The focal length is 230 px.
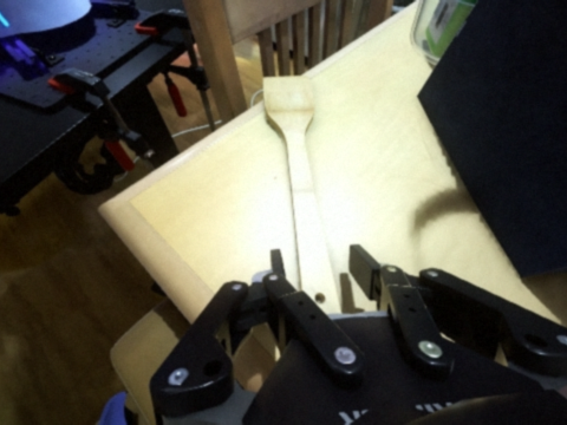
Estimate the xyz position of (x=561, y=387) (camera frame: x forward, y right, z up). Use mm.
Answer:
(71, 82, -52)

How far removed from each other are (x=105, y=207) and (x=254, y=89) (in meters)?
1.63

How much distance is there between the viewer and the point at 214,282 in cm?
17.9

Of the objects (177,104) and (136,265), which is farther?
(136,265)

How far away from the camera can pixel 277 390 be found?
0.215 feet

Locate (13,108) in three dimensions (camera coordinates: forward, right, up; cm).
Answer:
(32.7, -39.3, 15.2)

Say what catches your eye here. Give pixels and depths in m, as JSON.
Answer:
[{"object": "wooden spatula", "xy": [298, 106], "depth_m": 0.275}]

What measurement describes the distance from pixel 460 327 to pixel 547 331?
3.5 cm

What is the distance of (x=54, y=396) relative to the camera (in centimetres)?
73.5

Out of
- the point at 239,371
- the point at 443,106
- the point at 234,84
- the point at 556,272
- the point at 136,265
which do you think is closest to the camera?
the point at 239,371

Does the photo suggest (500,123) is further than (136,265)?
No

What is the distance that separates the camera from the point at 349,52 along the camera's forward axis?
358 millimetres

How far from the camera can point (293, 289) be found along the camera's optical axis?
108 mm

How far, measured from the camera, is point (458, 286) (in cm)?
10.9

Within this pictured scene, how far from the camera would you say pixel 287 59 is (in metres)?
0.42

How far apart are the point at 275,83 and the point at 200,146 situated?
13.3 cm

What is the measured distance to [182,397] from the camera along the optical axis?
0.206ft

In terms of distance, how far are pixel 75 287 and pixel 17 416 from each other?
0.39 meters
